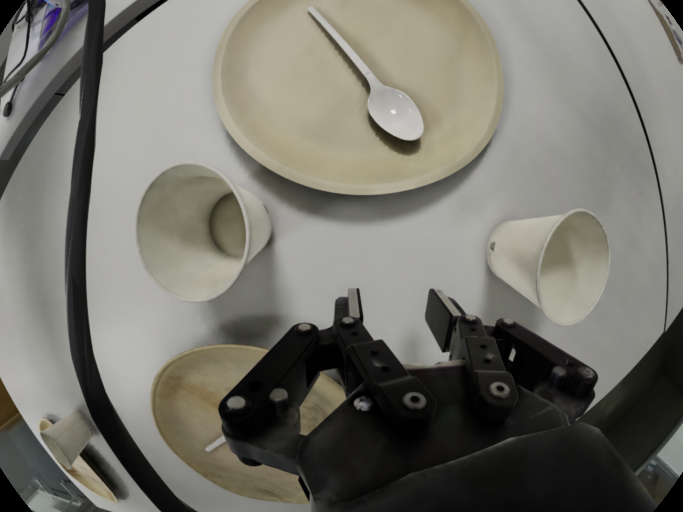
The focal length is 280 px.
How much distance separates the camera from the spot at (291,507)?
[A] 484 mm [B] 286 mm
[B]
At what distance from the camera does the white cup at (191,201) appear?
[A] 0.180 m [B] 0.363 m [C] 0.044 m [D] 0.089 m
[A]
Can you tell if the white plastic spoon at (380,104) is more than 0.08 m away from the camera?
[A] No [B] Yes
[B]
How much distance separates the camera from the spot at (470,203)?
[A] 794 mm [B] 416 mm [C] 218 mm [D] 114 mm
[C]
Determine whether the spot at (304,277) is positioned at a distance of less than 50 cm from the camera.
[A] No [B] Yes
[B]
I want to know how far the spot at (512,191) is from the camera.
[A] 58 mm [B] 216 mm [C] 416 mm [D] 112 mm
[B]
